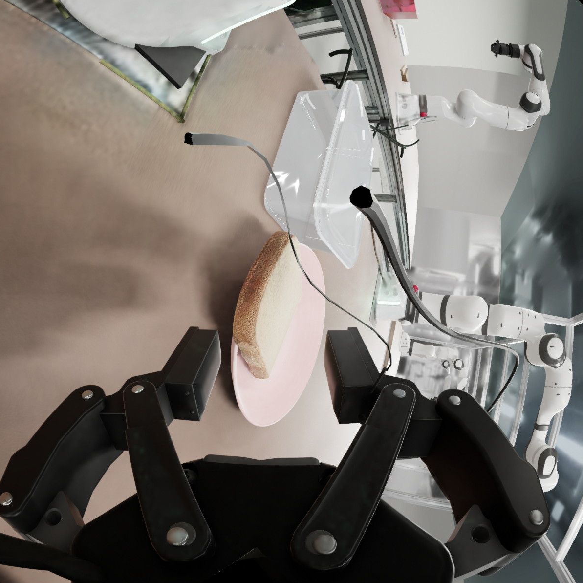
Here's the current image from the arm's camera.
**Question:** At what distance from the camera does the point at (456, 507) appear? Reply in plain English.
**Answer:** 6.0 centimeters from the camera.

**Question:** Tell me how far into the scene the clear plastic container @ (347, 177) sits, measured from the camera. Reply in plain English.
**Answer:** Around 28.7 centimeters.

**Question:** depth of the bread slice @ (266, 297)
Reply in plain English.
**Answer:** Maybe 20.6 centimeters.

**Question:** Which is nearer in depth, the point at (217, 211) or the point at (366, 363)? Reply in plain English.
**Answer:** The point at (366, 363) sits closer.

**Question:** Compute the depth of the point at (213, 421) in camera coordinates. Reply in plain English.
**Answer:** I'd say 24.8 centimeters.

